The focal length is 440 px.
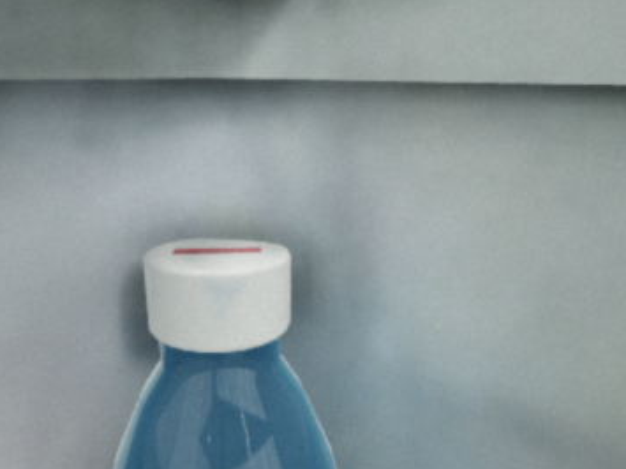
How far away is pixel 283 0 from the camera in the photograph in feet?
0.27

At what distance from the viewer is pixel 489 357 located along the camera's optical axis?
85mm

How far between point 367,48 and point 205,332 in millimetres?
56

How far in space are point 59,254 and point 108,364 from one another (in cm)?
3.0

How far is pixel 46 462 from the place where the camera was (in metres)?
0.09

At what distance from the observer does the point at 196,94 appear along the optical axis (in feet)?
0.32

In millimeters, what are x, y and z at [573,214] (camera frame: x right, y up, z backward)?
(38, 2, -74)

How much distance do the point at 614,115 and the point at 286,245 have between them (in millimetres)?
60

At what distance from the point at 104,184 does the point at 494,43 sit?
0.07 meters

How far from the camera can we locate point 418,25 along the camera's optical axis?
7.5 centimetres

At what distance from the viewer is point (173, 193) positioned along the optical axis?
0.10 m

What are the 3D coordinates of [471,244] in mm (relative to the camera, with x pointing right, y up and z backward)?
(26, -2, -83)

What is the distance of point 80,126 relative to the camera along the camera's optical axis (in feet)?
0.28

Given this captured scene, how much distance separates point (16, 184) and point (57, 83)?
0.02m

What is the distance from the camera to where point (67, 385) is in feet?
0.29

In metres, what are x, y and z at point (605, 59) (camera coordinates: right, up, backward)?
(0.036, 0.022, -0.066)

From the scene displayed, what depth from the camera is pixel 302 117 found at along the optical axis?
94mm

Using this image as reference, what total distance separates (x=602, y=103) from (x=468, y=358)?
46 millimetres
